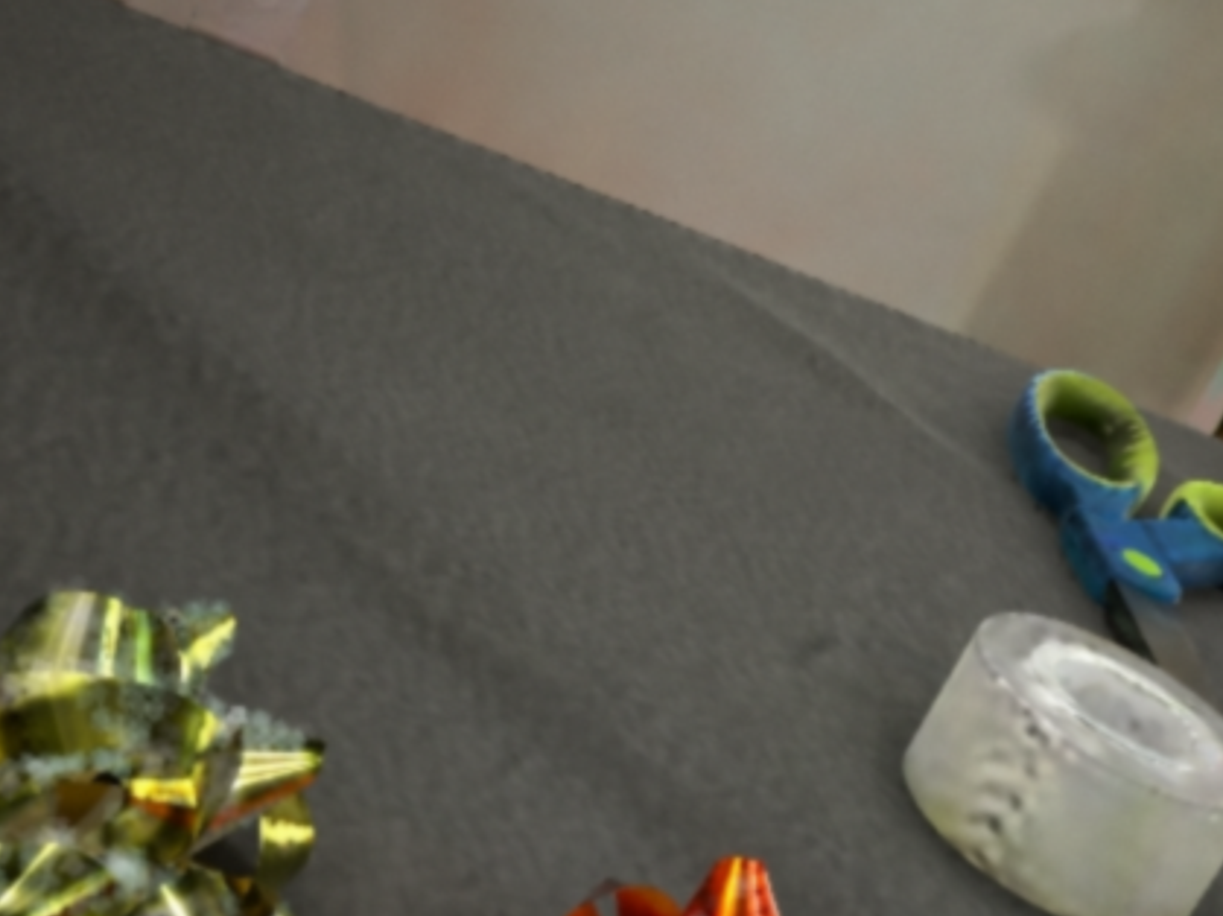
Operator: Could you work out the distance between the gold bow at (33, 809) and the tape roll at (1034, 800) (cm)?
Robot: ~18.2 cm
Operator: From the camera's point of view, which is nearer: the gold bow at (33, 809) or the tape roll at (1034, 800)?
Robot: The gold bow
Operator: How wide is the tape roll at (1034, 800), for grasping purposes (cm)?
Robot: ~5.2 cm
